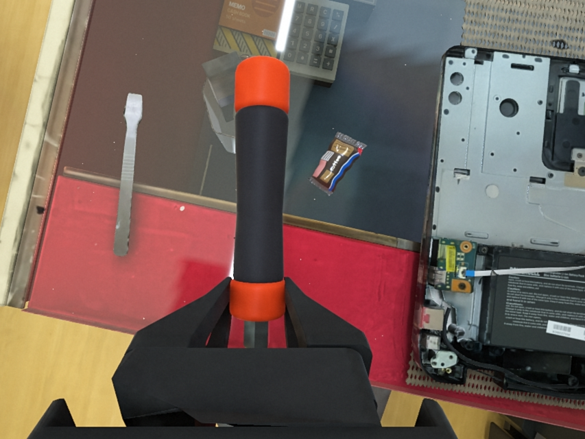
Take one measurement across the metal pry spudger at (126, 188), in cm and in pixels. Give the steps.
Physical span ~ 12.1 cm
Edges: (122, 255), (134, 93)
Apparent span = sqrt((134 - 122)**2 + (255 - 93)**2) = 162 px
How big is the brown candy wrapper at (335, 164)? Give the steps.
Physical span ~ 4.5 cm
Edges: (320, 189), (352, 138)
Apparent span = sqrt((352 - 320)**2 + (189 - 138)**2) = 60 px
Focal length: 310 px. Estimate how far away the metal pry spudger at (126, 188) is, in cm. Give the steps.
Depth = focal length * physical span / apparent span = 310 * 12.1 / 162 = 23.2 cm
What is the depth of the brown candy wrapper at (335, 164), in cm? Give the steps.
Depth = focal length * physical span / apparent span = 310 * 4.5 / 60 = 23.2 cm
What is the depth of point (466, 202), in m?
0.224
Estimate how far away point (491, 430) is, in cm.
105.7
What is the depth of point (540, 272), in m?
0.213
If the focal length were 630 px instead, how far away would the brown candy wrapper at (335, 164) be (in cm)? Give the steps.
Depth = focal length * physical span / apparent span = 630 * 4.5 / 60 = 47.2 cm
